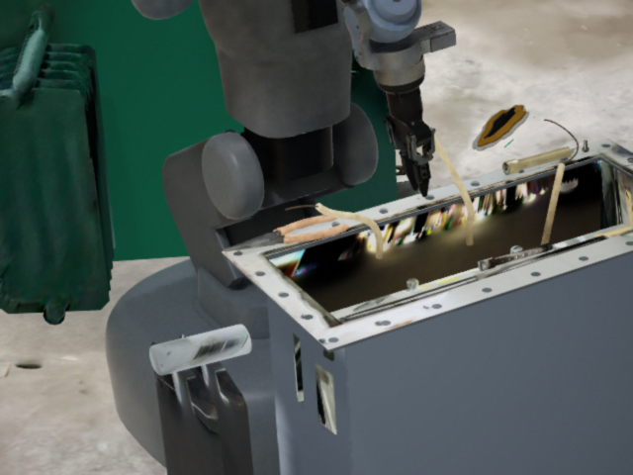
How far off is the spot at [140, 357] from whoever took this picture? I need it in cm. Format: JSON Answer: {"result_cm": 362}
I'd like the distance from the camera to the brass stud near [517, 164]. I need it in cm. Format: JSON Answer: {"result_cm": 325}
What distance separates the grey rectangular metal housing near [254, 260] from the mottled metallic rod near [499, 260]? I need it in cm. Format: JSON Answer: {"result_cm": 39}
